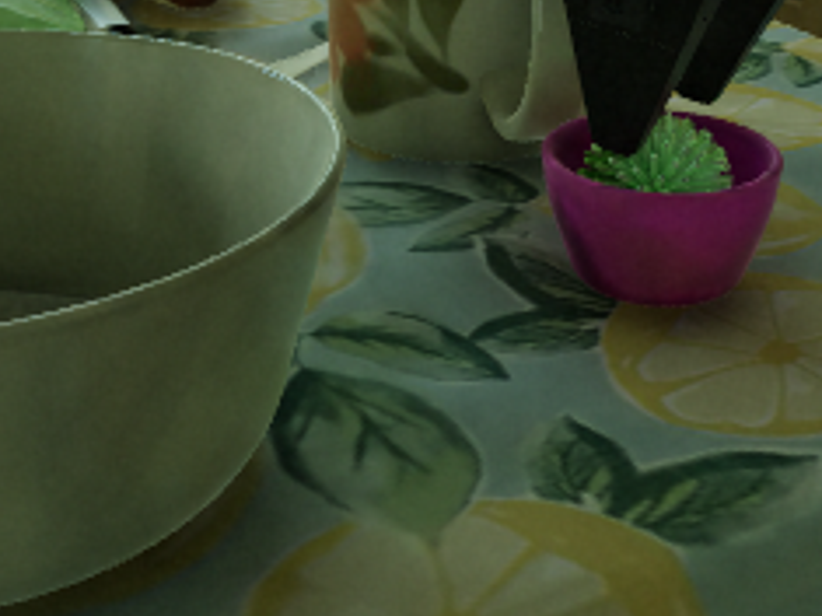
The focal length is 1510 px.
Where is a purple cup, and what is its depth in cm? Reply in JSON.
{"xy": [652, 264], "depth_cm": 35.0}
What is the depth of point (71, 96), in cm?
33.1
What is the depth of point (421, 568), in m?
0.266
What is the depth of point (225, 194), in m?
0.318
